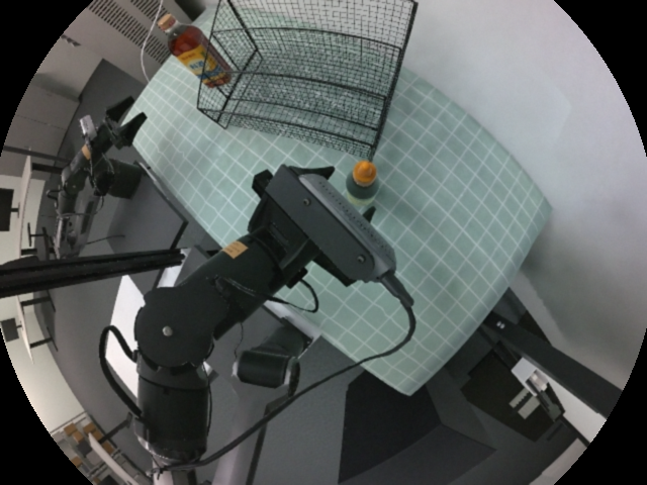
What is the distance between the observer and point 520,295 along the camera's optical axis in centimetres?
100.9

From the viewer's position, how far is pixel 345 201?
14.6 centimetres

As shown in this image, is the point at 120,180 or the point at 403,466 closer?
the point at 120,180

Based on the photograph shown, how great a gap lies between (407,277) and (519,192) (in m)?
0.34

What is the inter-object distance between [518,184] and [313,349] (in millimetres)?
1240

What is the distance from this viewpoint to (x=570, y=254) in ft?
1.32

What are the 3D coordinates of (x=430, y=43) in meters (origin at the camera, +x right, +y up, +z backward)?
(0.209, 0.390, -0.298)

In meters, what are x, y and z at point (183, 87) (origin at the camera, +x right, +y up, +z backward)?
(-0.418, 0.463, -0.489)

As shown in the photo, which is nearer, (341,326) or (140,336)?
(140,336)

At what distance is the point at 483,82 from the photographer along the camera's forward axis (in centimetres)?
29.0

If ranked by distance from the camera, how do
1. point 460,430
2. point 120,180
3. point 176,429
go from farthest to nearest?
1. point 460,430
2. point 120,180
3. point 176,429

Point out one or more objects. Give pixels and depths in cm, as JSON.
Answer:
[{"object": "small dark seasoning bottle", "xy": [361, 192], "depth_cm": 33.1}, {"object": "large brown seasoning bottle", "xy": [186, 37], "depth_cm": 27.3}, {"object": "black wire rack", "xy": [372, 148], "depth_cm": 32.3}]

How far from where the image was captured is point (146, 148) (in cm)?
51.0

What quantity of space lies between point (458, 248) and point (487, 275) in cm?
10.0

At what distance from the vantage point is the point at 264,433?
0.23m

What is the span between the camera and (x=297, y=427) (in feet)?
4.18

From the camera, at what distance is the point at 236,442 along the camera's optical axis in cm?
10.8

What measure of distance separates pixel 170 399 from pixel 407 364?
472 millimetres
